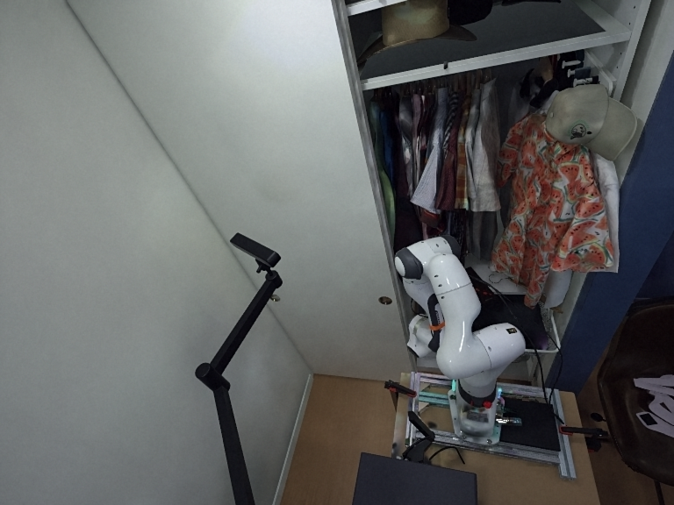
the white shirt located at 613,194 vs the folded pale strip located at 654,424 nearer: The white shirt
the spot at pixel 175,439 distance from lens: 123.0 centimetres
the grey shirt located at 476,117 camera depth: 113.4 centimetres
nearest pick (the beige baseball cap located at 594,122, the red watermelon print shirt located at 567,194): The beige baseball cap
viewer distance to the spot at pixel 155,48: 94.9 centimetres
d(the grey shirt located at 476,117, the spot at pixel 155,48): 101.0 centimetres
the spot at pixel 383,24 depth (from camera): 102.9 centimetres
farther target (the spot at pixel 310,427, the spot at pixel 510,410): The spot at pixel 310,427
